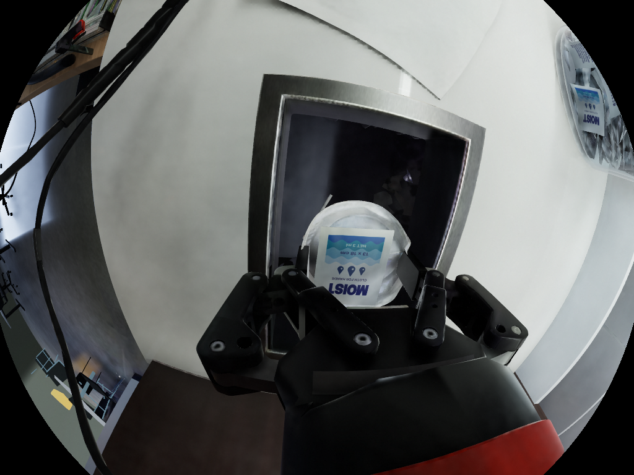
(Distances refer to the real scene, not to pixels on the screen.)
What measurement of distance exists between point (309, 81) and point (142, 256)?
0.231 meters

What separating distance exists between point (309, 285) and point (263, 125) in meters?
0.118

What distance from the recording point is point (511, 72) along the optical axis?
117 millimetres

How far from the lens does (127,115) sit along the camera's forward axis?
0.448ft

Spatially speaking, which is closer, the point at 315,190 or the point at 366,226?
the point at 366,226

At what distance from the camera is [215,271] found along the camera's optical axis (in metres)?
0.195

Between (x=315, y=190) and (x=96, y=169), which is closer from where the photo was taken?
(x=96, y=169)

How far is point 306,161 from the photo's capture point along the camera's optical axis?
0.502m

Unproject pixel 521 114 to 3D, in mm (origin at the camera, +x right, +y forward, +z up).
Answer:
(200, 133, 121)

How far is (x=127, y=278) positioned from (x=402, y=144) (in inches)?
23.28

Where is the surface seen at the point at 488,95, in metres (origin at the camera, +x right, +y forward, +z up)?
(0.151, 0.131, 0.126)

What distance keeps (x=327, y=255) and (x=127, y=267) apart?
0.234m

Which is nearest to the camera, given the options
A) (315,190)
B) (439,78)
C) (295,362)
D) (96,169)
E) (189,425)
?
(295,362)

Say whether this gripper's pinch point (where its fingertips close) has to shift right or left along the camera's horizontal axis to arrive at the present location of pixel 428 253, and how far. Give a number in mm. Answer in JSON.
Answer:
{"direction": "right", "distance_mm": 86}

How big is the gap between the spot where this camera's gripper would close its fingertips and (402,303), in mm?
131

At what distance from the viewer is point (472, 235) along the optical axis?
181 millimetres

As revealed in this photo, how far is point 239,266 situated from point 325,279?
8.7 cm

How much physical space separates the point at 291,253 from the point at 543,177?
546 millimetres

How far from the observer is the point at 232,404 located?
0.240 metres

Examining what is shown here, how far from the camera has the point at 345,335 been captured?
71 millimetres

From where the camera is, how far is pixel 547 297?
221 mm

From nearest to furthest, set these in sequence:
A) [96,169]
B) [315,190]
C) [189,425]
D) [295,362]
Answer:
1. [295,362]
2. [96,169]
3. [189,425]
4. [315,190]

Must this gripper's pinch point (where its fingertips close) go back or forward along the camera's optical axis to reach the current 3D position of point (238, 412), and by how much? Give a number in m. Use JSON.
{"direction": "forward", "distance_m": 0.061}

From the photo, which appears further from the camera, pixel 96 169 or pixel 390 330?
pixel 96 169

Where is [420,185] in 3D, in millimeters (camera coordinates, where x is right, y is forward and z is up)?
(117, 235, 59)

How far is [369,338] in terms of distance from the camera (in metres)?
0.069

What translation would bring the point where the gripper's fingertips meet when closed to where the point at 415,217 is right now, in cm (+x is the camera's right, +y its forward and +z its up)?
(8.6, 7.4, 3.7)
